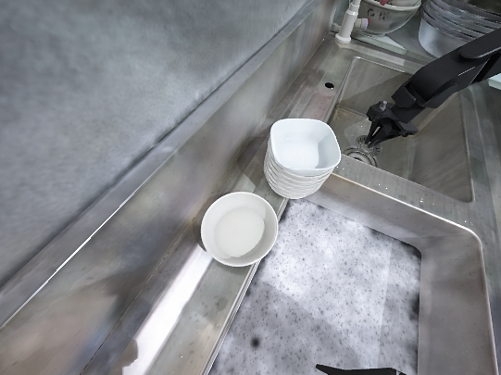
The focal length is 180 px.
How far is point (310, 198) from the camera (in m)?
0.419
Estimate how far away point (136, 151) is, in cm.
15.6
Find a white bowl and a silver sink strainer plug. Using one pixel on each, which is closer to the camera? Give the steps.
White bowl: at (317, 143), depth ≈ 26.6 cm
Silver sink strainer plug: at (373, 152), depth ≈ 52.7 cm
Compare the depths: 26.6 < 52.7
Closer: white bowl
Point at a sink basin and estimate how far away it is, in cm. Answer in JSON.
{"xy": [446, 354], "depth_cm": 26.8}
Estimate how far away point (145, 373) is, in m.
0.186
